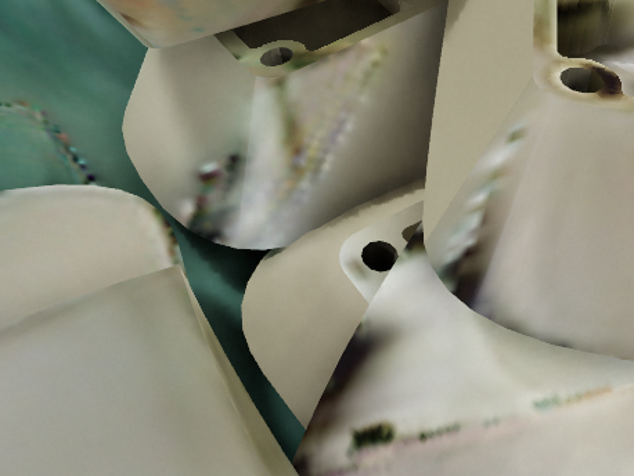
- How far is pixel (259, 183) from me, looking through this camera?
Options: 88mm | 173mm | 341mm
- 173mm
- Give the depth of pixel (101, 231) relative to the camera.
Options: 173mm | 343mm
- 173mm
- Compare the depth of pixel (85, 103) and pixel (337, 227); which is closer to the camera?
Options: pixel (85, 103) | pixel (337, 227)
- pixel (337, 227)
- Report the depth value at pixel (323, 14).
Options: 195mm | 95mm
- 195mm
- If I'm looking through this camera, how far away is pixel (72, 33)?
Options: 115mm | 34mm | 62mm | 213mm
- 213mm
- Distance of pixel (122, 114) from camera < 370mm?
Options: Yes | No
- Yes
